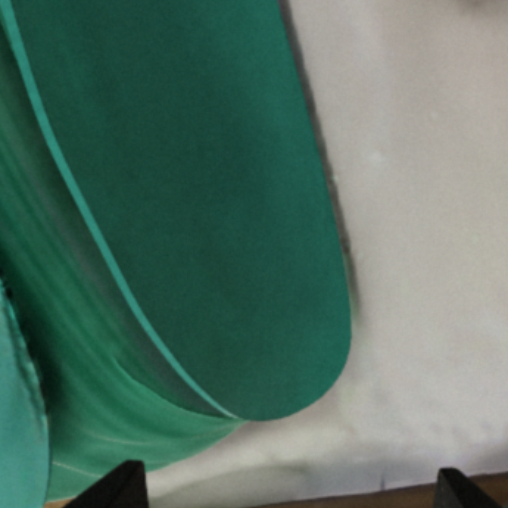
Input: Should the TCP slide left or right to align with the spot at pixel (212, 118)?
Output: From what I can see, left.
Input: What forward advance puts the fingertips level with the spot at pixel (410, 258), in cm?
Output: Close to 8.9 cm.
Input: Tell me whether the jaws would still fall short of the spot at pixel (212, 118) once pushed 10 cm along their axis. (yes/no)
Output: No.
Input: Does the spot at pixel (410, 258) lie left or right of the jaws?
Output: Should be right.
